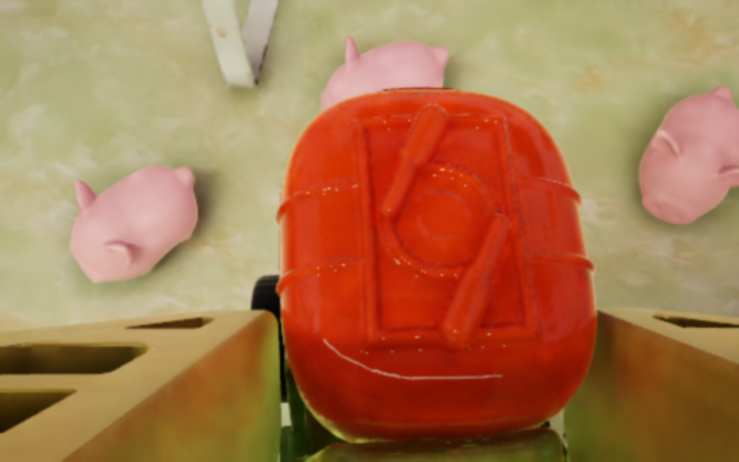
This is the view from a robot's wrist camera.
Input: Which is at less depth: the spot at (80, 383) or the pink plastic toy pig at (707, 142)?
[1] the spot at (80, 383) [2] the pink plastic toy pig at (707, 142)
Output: 1
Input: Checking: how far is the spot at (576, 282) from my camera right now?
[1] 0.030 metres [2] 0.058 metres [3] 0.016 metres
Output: 2
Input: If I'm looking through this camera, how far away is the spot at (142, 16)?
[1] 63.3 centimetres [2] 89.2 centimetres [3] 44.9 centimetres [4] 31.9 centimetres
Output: 4
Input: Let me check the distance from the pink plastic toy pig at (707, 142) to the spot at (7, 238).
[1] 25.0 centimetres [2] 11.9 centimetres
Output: 1
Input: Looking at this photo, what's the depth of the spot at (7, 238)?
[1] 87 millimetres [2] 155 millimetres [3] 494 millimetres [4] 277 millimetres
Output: 4
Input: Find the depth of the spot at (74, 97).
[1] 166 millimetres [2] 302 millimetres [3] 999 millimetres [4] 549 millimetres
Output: 2
